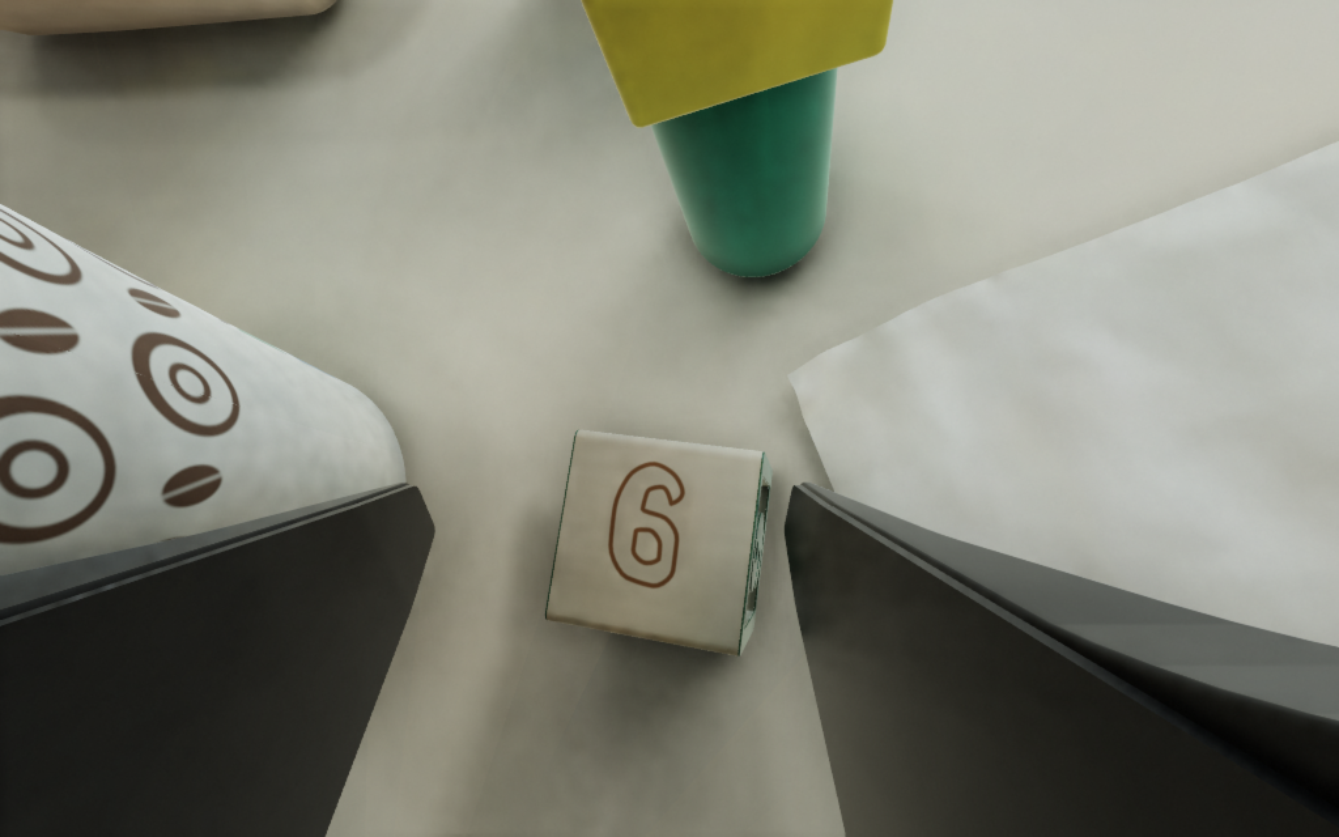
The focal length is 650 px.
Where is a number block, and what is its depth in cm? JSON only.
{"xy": [701, 556], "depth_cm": 9.6}
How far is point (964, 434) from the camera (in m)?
0.119
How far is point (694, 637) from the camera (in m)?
0.094
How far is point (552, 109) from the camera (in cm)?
15.0
